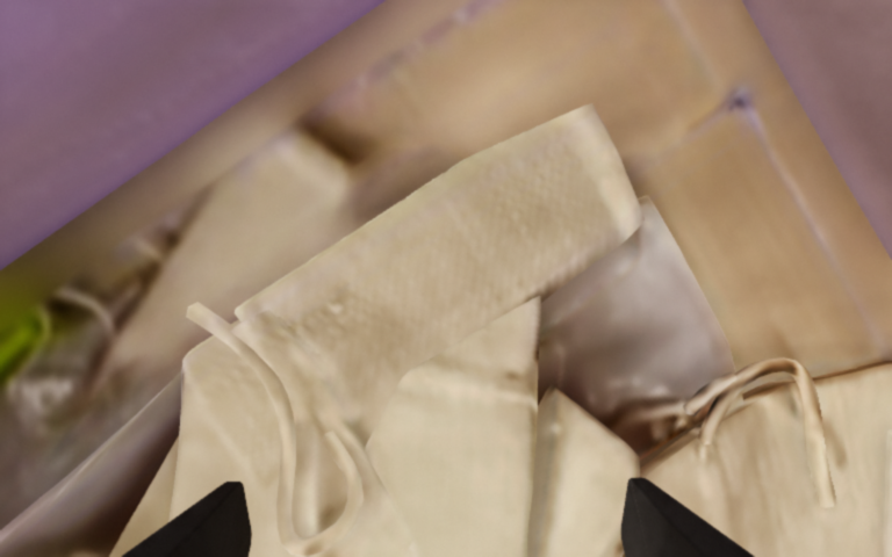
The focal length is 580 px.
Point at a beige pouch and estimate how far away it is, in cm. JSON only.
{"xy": [472, 471], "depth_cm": 11.4}
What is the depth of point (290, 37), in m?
0.119
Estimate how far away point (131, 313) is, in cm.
14.1
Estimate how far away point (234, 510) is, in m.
0.099
